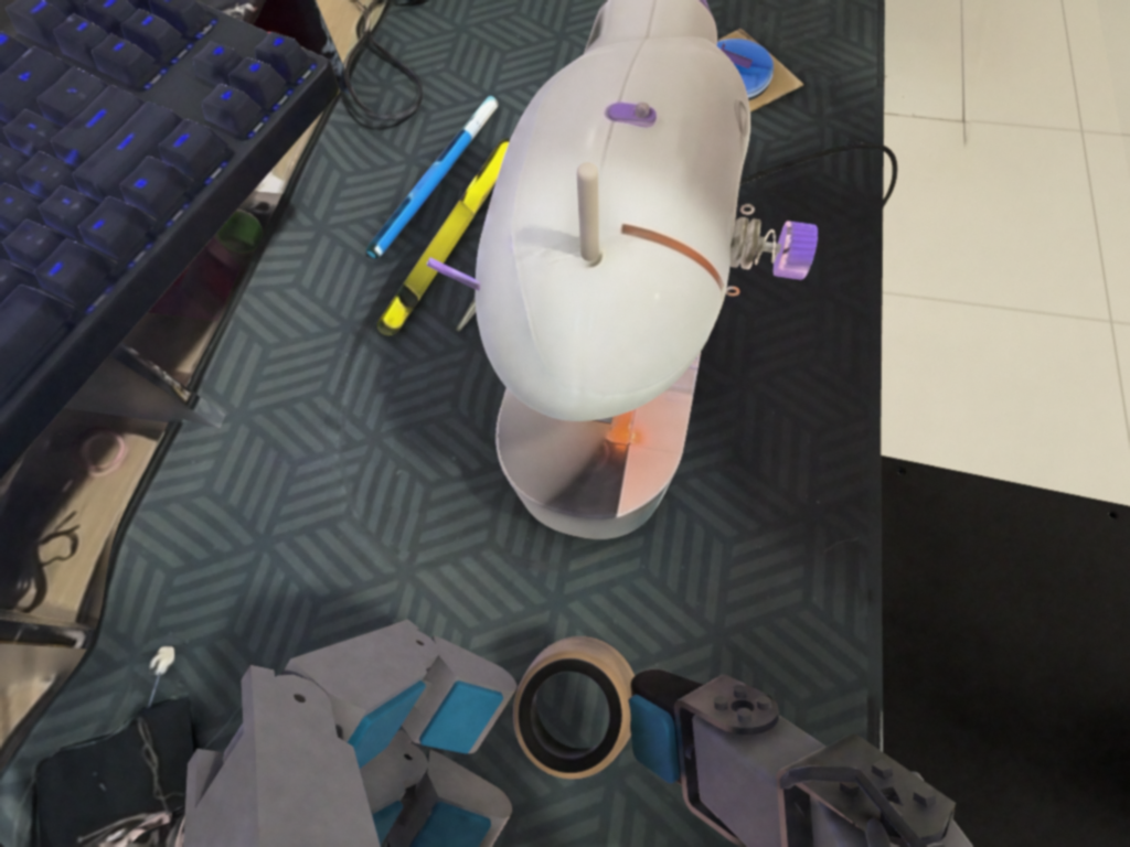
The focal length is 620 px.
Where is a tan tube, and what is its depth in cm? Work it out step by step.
Position in the image: (572, 656)
Edges: (513, 704), (629, 710)
Span in the image = √((629 − 513)² + (710 − 704)²) = 116 px
True span ≈ 3.6 cm
Depth = focal length × true span ÷ span in the image = 620 × 3.6 ÷ 116 = 19.2 cm
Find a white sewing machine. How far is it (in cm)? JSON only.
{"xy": [636, 130], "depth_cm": 19.4}
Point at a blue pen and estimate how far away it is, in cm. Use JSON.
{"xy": [458, 141], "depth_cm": 43.7}
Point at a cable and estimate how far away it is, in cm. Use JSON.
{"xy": [387, 54], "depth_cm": 48.3}
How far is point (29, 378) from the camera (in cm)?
23.1
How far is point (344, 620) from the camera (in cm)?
32.4
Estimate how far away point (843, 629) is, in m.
0.31
